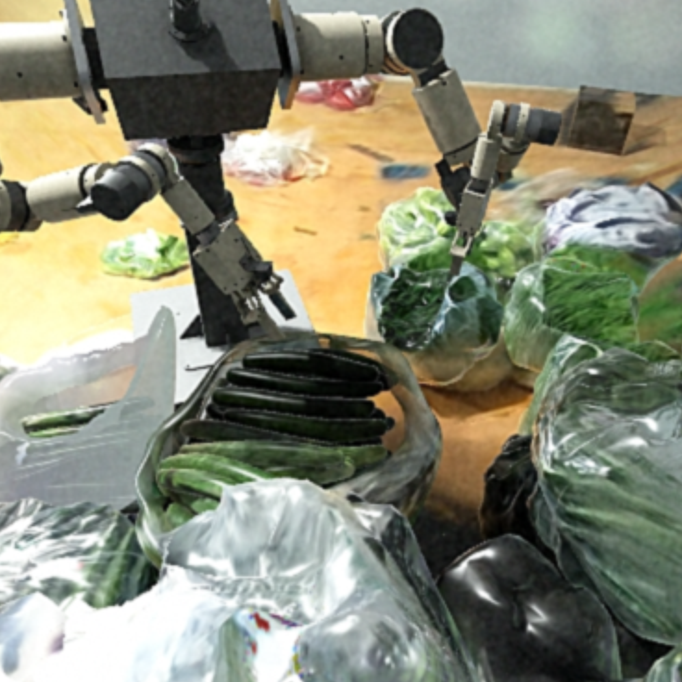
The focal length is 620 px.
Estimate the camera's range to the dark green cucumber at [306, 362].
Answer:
108.5 cm
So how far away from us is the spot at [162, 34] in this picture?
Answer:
105.2 cm
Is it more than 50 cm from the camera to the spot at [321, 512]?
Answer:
Yes
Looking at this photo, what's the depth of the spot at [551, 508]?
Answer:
98.1 cm
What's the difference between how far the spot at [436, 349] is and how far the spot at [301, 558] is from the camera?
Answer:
107.3 cm
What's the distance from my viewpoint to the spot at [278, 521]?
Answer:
79.7 cm
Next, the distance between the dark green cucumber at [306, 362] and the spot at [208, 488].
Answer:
28.6 cm
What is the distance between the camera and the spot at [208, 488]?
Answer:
89.4 cm
